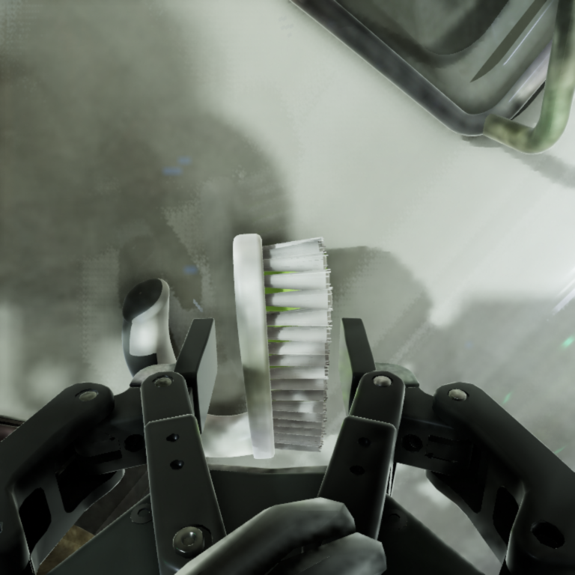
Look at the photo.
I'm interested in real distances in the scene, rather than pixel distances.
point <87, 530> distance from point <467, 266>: 22.9 centimeters.
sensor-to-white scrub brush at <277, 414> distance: 19.9 centimeters.
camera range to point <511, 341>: 22.2 centimeters.
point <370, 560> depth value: 6.2 centimeters.
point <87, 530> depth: 28.2 centimeters.
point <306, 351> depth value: 17.3 centimeters.
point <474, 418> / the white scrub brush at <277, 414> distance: 8.5 centimeters.
